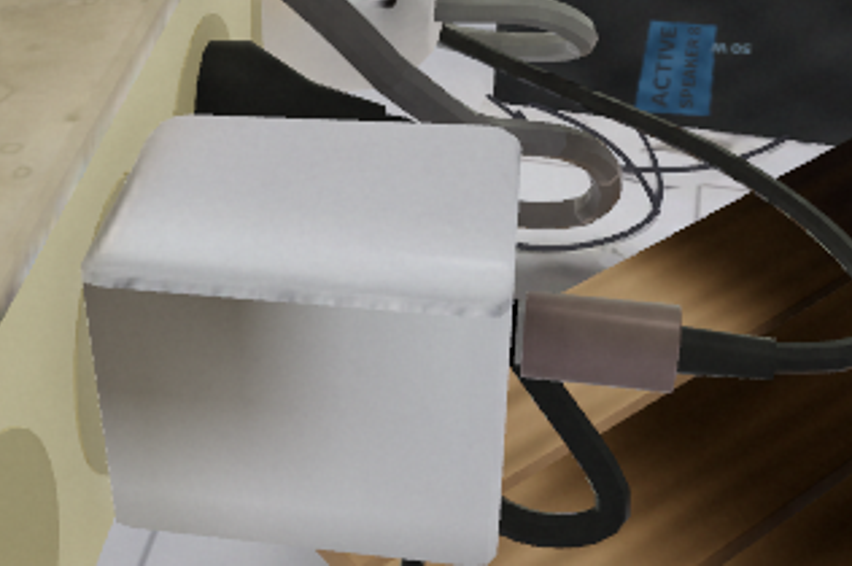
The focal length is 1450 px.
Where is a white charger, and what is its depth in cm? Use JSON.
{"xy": [260, 303], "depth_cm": 14.4}
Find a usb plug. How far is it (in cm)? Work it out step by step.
Pixel: (586, 327)
Edges: (515, 333), (776, 358)
Apparent size = √((776 − 515)² + (358 − 333)²) = 262 px
Real size ≈ 2.7 cm
Depth = focal length × real size ÷ apparent size = 1450 × 2.7 ÷ 262 = 14.9 cm
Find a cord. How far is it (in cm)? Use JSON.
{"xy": [834, 354], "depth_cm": 15.5}
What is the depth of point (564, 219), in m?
0.301
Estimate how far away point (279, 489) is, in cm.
15.8
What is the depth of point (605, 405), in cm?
55.2
